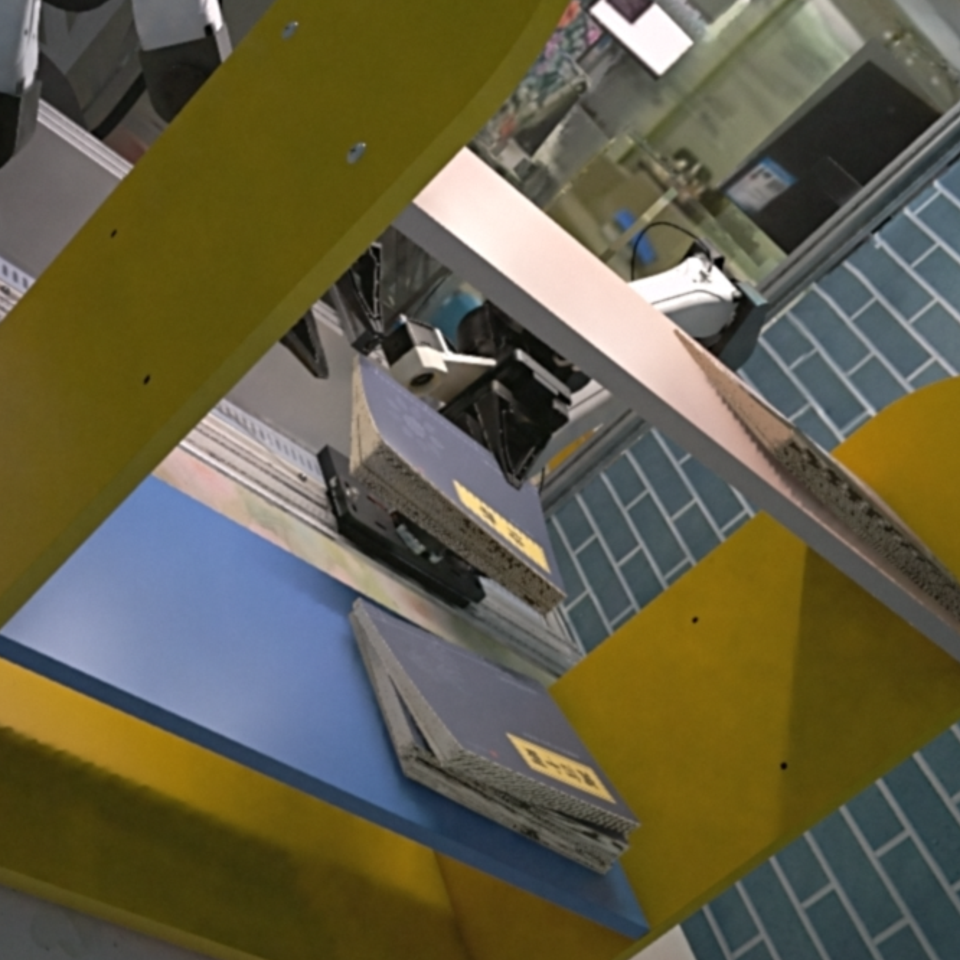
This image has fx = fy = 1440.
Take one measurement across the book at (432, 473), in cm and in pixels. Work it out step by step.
Physical span: about 18.9 cm
Endpoints: (351, 412), (557, 568)
Span in the image = sqrt((557 - 351)^2 + (568 - 412)^2) = 258 px
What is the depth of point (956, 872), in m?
1.20
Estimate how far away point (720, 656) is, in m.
0.94
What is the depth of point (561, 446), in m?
1.40
